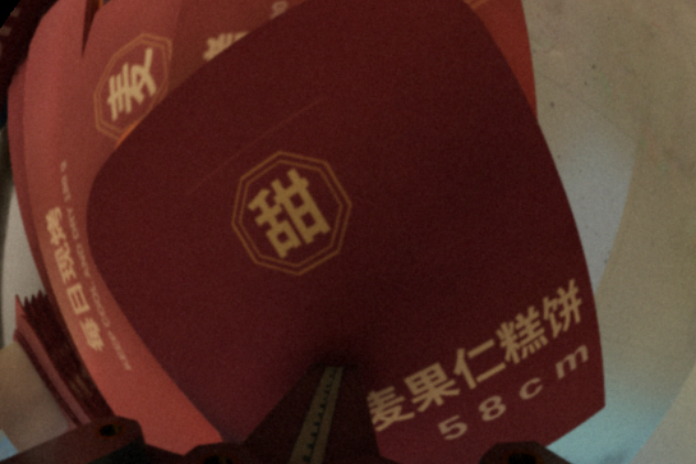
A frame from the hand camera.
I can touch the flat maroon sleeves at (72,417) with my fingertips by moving 7 inches left, 2 inches down and 1 inch forward.
